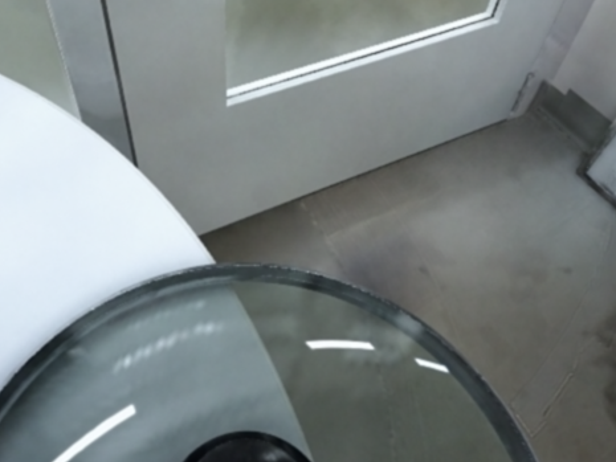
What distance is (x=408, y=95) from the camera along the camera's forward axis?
1202mm

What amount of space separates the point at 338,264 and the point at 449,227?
0.261 m

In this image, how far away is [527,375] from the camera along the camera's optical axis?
1.098 metres

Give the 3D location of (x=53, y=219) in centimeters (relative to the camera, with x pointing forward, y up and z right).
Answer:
(32.4, 0.7, -14.3)

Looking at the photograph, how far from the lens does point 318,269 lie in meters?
1.189

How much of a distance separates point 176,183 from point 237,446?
0.876m

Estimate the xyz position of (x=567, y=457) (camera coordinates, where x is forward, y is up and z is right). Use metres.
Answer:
(1.018, -0.362, 0.414)

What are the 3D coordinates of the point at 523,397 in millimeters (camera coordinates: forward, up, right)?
(1072, -284, 366)

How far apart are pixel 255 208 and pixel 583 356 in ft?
2.186

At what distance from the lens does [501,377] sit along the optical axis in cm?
108.9

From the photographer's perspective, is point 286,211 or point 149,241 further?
point 286,211

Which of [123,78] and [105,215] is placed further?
[123,78]

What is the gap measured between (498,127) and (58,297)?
4.441 ft

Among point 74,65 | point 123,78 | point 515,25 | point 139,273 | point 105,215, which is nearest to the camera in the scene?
point 139,273

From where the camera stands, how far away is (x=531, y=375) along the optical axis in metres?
1.098

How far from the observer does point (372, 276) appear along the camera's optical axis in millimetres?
1192

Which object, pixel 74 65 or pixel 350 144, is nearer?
pixel 74 65

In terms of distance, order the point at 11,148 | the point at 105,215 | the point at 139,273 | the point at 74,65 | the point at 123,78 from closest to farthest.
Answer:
the point at 139,273 < the point at 105,215 < the point at 11,148 < the point at 74,65 < the point at 123,78

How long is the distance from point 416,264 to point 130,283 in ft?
3.165

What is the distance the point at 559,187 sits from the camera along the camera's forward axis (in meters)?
1.379

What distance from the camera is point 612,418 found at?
1.065m

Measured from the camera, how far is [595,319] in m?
1.180

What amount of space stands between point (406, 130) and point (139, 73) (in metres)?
0.648
